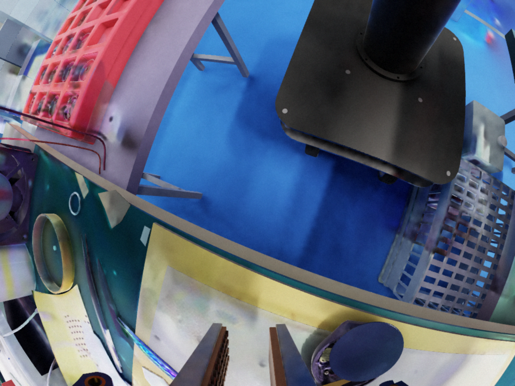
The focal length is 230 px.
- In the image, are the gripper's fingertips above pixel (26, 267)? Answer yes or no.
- No.
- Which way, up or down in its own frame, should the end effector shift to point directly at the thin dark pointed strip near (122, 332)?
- It's down.
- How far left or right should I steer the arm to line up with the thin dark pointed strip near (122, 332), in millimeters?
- 109 millimeters left, roughly.
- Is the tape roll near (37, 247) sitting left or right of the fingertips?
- I'd say left.
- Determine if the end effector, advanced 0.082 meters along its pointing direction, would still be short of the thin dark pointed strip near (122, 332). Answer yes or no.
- No.
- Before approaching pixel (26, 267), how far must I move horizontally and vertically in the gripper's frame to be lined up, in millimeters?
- Move 295 millimeters left and 14 millimeters down.
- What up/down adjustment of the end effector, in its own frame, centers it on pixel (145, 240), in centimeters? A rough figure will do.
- It's 4 centimeters up in the gripper's frame.
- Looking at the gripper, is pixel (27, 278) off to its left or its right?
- Looks like left.
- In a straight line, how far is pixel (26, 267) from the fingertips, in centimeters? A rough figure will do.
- Around 31 centimeters to pixel (26, 267).
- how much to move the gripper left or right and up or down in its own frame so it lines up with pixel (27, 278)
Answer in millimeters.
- Move 294 millimeters left and 29 millimeters down.
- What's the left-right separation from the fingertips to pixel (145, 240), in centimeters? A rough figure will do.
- Roughly 7 centimeters left for pixel (145, 240).
